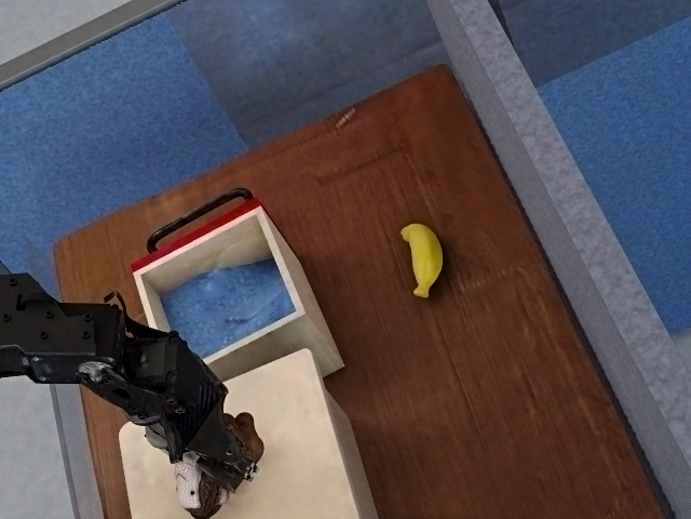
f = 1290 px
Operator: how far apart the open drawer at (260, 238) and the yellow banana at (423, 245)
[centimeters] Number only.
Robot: 13.0
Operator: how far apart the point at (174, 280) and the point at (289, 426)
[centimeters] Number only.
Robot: 20.7
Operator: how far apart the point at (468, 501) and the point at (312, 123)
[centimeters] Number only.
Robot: 39.5
